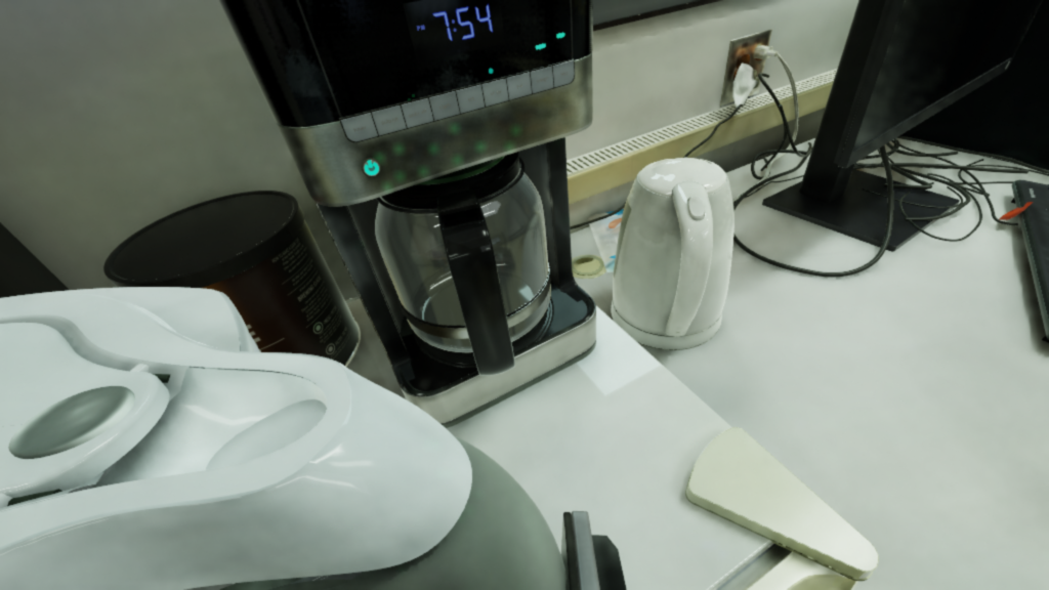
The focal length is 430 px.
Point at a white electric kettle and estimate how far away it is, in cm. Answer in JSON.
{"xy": [670, 203], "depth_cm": 48.9}
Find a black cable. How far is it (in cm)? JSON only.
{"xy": [888, 229], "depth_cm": 70.2}
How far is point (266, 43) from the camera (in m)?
0.196
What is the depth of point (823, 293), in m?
0.654
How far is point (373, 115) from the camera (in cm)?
22.5
